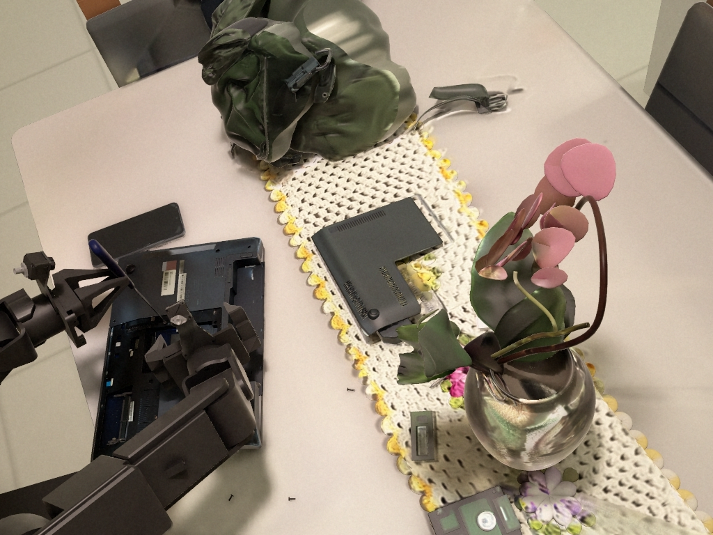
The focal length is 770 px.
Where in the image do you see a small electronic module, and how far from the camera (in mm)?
(424, 437), 1025 mm

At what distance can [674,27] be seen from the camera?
2.038m

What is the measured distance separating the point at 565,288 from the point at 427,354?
0.713ft

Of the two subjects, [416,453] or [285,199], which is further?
[285,199]

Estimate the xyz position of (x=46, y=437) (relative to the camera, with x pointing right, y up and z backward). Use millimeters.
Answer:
(-805, -443, -1993)

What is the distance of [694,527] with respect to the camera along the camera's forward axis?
0.916 meters

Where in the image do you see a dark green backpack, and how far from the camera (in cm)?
[290,60], 117.4 cm

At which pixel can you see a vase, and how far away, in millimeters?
(526, 373), 848 millimeters

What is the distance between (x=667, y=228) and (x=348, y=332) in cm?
50.2

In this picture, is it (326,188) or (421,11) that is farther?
(421,11)

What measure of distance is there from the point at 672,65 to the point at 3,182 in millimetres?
2098

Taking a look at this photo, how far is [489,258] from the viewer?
0.822 m

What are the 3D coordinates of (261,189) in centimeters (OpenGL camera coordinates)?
(-16.3, 13.3, -131.5)

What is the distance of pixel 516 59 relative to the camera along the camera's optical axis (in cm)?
138.7

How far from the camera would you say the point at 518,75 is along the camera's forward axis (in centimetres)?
136.5

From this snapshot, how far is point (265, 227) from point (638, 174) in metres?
0.604

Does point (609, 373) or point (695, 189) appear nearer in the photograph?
point (609, 373)

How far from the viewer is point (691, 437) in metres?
0.977

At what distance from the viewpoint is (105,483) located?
76.3cm

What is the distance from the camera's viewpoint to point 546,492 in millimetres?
962
